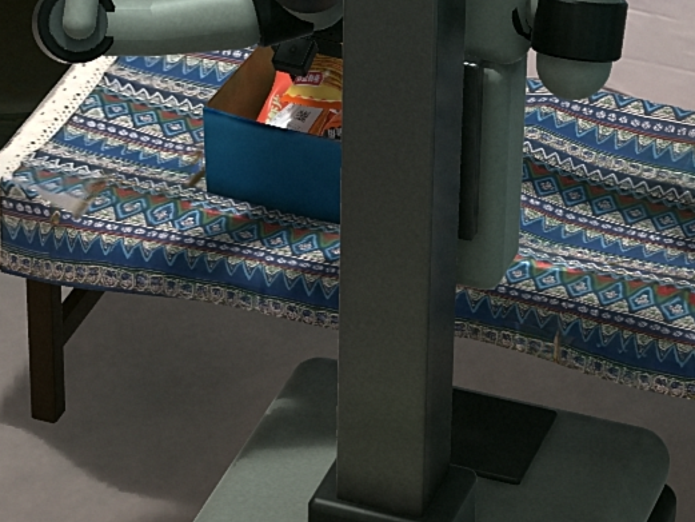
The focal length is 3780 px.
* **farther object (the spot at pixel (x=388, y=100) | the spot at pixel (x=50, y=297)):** spot at pixel (x=50, y=297)
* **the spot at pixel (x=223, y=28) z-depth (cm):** 409
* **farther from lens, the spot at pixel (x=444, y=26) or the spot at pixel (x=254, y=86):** spot at pixel (x=254, y=86)
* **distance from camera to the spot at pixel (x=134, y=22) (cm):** 407
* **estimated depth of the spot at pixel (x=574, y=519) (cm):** 428
